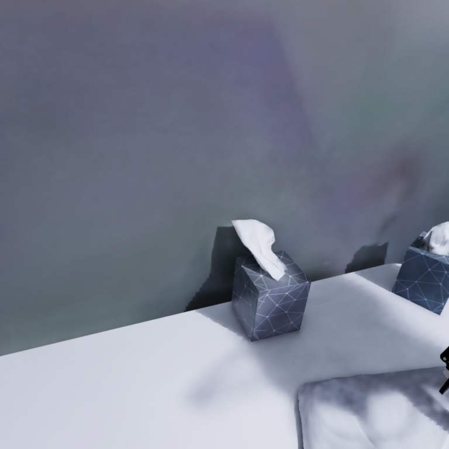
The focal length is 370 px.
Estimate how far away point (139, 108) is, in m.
0.552
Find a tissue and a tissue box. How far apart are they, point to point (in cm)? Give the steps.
Tissue: at (258, 230), depth: about 71.8 cm
Tissue box: at (282, 307), depth: about 68.2 cm
Gap across the image: about 14.7 cm
Depth gap = 71.8 - 68.2 = 3.6 cm
Straight-line distance = sqrt(gap across the image^2 + depth gap^2) = sqrt(14.7^2 + 3.6^2) = 15.1 cm
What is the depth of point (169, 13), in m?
0.506
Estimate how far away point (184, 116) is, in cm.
58.5
